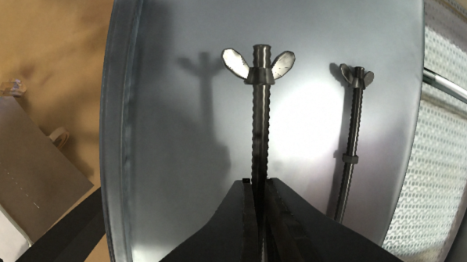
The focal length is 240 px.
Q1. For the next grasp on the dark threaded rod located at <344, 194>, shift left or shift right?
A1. right

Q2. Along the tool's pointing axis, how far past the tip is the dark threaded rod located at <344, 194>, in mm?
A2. 24

